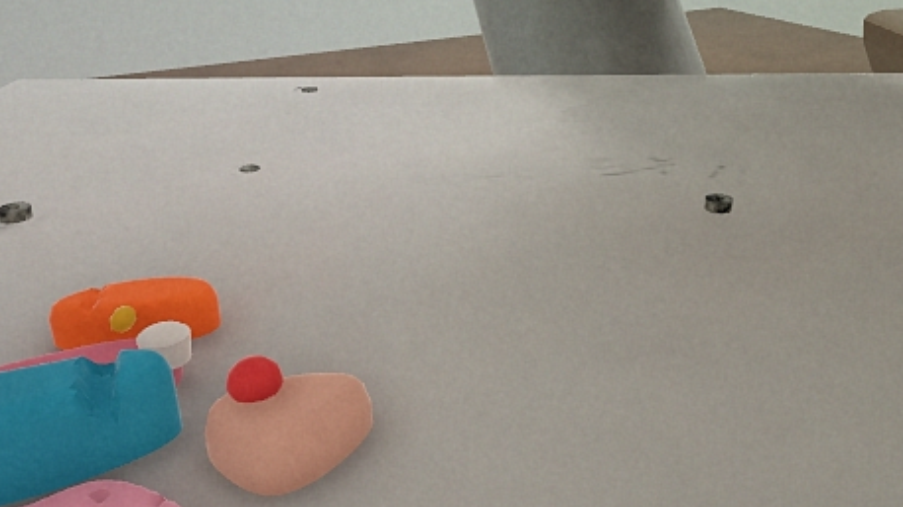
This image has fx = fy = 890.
how wide the peach toy at (290,417) is? [cm] Format: JSON -> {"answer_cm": 3.2}
Please report the distance between the lens and the peach toy at (290,417). [cm] Format: JSON -> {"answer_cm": 18.7}
